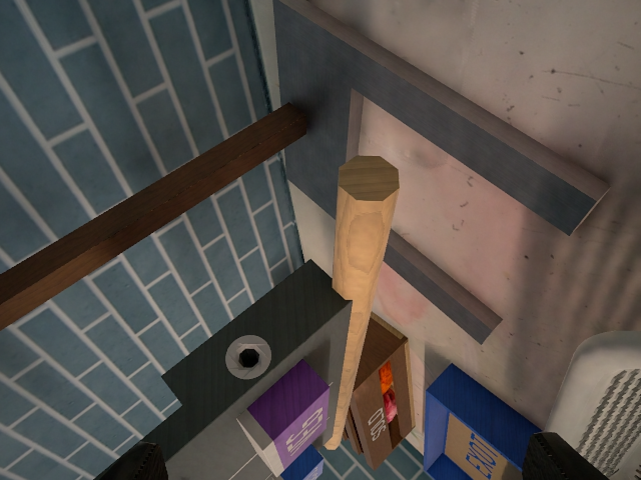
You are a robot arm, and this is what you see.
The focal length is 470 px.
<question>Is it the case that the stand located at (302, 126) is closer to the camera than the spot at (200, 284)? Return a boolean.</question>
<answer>true</answer>
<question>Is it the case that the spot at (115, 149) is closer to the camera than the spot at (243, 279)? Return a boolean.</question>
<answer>true</answer>
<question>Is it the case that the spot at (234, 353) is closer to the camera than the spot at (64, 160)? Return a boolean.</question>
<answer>true</answer>
